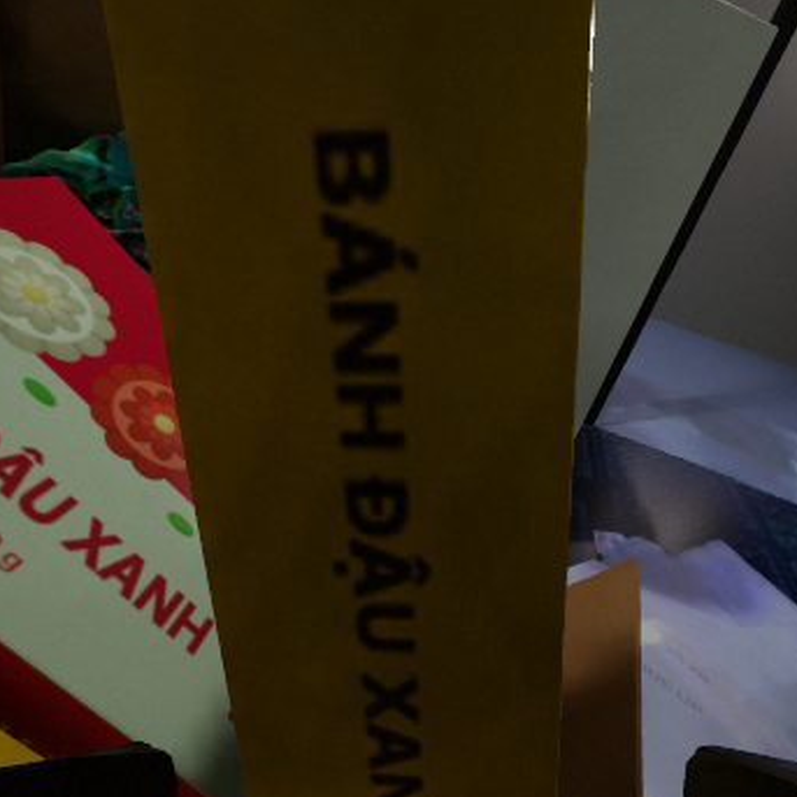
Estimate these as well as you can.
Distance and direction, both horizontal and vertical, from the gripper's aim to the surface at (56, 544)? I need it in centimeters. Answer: left 9.3 and up 0.9
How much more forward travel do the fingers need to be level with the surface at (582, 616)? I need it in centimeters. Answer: 10.8
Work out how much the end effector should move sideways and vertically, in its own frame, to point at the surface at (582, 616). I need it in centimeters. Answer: right 4.9 and down 5.5
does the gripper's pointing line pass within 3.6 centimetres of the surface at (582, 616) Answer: No
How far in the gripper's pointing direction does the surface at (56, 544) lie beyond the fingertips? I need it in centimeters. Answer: 4.9
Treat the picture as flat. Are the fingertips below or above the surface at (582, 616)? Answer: Below
